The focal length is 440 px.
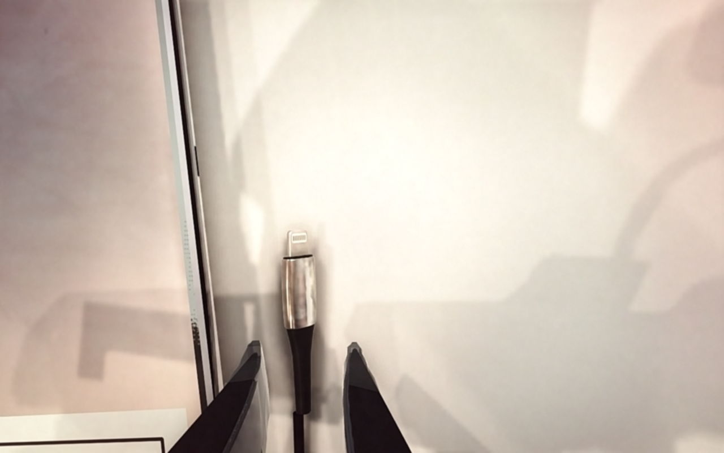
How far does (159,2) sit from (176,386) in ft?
0.328

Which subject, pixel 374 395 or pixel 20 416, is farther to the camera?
pixel 20 416

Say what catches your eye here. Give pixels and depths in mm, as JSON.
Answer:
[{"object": "black charging cable", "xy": [297, 436], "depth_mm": 123}, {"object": "charging plug", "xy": [301, 321], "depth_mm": 120}]

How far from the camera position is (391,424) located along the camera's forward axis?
0.263 feet

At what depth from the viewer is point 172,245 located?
0.113 metres

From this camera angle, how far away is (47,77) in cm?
12.1

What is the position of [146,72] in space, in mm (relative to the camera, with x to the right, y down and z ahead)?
(-56, -40, 115)

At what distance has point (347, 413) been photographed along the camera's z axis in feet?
0.275

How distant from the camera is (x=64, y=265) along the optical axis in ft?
0.391

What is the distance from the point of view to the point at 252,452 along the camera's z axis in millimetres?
90

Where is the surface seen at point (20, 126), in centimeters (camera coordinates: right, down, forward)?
(-9.5, -2.8, 12.2)

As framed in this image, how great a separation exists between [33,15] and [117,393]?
0.347ft

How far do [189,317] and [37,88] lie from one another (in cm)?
7.7

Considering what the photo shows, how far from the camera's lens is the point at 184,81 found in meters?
0.123

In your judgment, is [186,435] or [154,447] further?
[154,447]

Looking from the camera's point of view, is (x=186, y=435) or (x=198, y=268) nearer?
(x=186, y=435)

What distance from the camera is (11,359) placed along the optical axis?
0.400 ft
